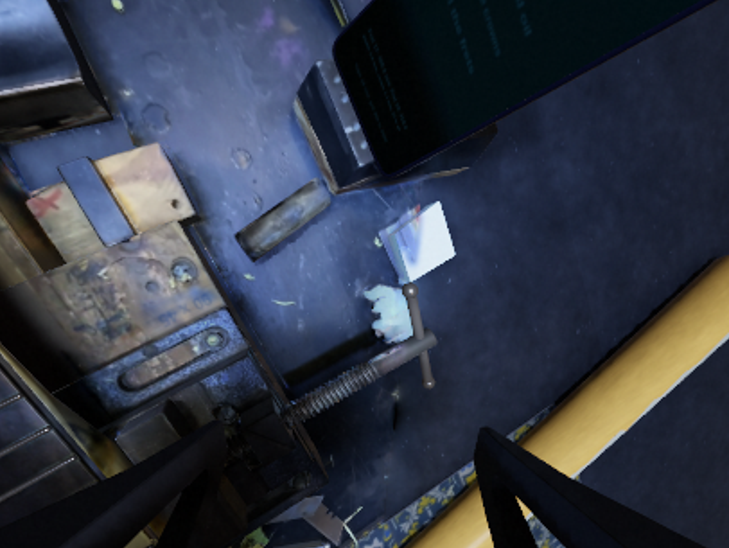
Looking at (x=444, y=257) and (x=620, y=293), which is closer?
(x=444, y=257)

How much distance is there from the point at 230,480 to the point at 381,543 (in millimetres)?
182

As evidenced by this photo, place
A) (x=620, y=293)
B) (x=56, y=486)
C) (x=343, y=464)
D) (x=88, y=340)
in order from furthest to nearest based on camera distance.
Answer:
(x=620, y=293), (x=343, y=464), (x=88, y=340), (x=56, y=486)

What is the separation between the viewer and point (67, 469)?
0.13 meters

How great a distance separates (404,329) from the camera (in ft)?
0.90

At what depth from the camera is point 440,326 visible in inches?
11.70

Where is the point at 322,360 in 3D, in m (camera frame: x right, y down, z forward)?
(-0.033, 0.073, 0.263)

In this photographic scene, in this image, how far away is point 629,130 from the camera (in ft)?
1.19

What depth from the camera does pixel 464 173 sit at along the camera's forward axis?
11.98 inches

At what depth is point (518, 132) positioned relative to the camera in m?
0.32

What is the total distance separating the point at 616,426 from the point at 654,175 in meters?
0.25

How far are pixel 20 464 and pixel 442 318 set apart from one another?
27.0 centimetres

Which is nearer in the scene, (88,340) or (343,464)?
(88,340)

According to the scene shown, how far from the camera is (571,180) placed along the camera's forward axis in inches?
13.41

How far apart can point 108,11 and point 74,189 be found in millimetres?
111

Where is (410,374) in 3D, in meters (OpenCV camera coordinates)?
(0.039, 0.092, 0.287)

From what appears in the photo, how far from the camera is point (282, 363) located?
0.25m
